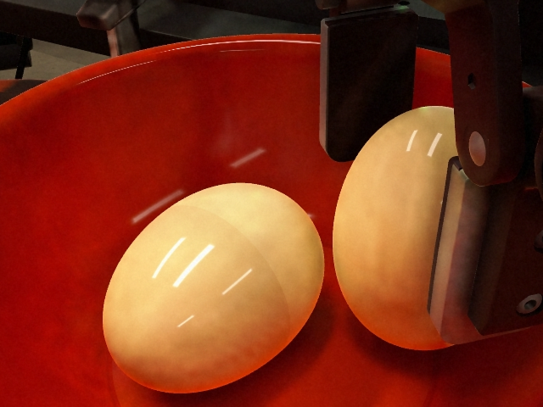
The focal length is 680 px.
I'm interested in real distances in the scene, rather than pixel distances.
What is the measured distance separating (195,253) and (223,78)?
3.37 inches

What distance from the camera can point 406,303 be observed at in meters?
0.150

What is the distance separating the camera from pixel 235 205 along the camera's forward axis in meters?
0.157

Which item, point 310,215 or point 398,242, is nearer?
point 398,242

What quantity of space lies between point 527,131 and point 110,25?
24.1 cm

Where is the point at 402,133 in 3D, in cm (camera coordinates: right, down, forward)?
(2.8, -1.5, 14.7)

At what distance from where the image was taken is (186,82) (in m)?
0.213

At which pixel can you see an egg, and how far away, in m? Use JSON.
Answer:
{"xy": [223, 298], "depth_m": 0.144}

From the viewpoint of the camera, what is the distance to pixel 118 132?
0.678ft

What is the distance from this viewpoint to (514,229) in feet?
0.326

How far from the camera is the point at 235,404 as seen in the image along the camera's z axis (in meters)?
0.167

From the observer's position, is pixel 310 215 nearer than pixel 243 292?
No

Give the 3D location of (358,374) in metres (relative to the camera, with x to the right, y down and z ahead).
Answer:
(0.022, 0.043, 0.173)

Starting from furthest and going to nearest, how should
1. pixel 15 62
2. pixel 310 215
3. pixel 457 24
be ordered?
pixel 15 62
pixel 310 215
pixel 457 24

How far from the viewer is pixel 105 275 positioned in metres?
0.197

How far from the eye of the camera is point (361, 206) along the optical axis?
0.150 m

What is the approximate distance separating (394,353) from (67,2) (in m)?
0.273
